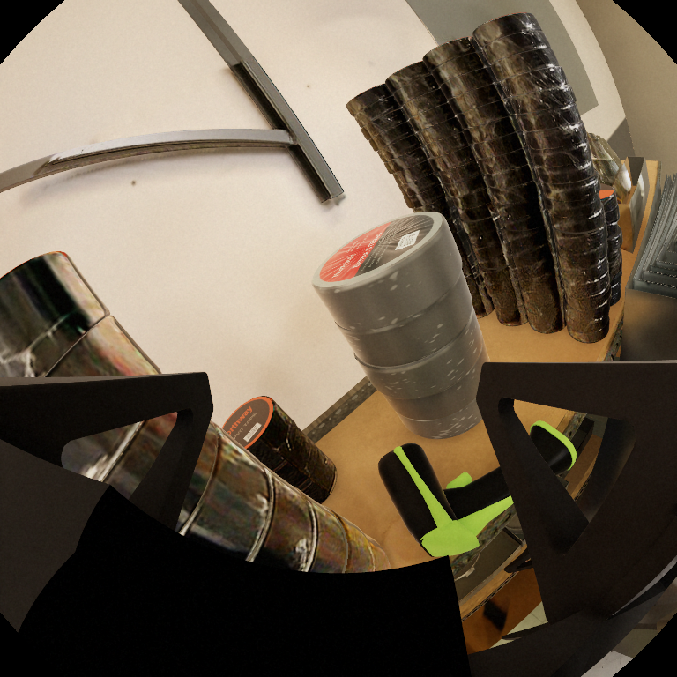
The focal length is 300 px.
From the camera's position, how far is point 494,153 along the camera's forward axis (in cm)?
25.3

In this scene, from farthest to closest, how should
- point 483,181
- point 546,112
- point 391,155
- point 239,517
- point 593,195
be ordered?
point 391,155, point 483,181, point 593,195, point 546,112, point 239,517

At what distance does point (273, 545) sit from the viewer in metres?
0.154

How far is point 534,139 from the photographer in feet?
0.672

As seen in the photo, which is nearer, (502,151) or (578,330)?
(502,151)

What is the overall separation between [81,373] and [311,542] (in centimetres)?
18.3

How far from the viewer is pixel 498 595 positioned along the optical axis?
1.722 feet

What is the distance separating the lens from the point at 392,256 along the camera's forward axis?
24.0cm

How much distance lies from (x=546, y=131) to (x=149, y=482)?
0.361m

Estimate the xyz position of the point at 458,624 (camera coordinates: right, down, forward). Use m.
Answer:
(0.006, 0.015, 0.009)

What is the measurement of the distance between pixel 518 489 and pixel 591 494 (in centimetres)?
80.7

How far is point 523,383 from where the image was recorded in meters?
0.066

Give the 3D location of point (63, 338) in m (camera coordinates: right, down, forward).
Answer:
(-0.123, 0.000, 0.094)

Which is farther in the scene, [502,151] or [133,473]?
[502,151]

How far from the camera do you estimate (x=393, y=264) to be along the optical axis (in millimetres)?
225

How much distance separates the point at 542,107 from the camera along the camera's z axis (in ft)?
0.557

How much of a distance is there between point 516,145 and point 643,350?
0.294 metres
